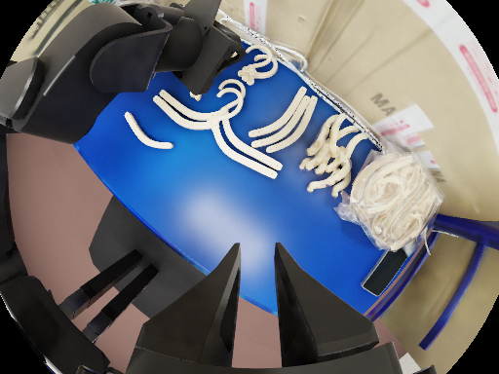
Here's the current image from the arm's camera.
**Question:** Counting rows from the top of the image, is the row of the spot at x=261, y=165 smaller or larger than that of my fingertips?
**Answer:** smaller

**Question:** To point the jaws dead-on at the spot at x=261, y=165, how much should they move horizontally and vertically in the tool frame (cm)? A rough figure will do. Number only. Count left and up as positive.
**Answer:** -1, -1

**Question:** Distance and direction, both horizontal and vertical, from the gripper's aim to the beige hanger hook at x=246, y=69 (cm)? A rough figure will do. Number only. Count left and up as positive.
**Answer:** 2, 14

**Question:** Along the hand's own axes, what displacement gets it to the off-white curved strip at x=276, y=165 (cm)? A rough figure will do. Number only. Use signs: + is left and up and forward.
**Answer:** -3, -1, 19

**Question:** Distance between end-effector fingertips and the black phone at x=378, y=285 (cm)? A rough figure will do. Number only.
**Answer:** 38

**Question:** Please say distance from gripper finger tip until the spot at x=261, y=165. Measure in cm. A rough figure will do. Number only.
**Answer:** 19

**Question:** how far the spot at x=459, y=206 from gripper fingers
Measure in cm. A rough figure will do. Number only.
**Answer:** 45

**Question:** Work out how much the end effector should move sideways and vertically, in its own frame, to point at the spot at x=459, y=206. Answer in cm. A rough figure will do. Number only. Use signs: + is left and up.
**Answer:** -44, -5

